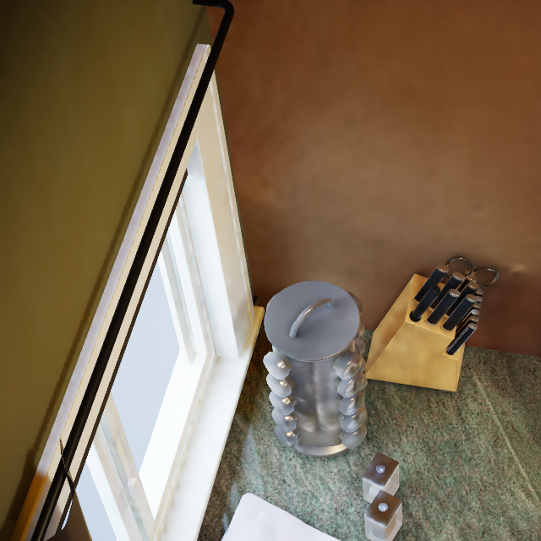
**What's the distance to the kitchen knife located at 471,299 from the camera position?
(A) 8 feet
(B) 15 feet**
A

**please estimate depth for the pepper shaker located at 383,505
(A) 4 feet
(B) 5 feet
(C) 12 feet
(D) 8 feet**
D

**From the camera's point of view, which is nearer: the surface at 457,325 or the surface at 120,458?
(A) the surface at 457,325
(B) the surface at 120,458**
B

